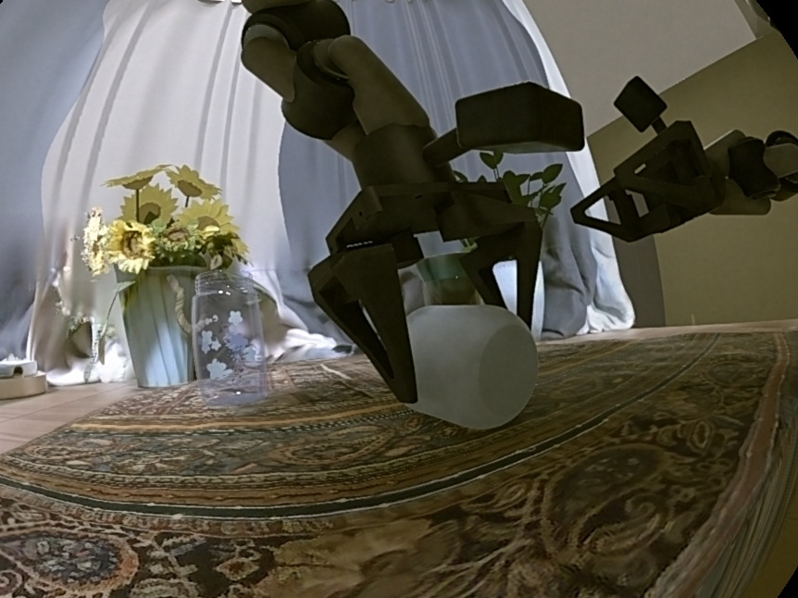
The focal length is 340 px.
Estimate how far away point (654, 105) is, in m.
0.187
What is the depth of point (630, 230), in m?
0.255
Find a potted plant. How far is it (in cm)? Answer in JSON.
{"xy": [509, 180], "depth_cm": 52.6}
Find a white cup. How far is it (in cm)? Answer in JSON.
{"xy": [495, 350], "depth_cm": 15.3}
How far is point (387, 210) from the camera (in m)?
0.165
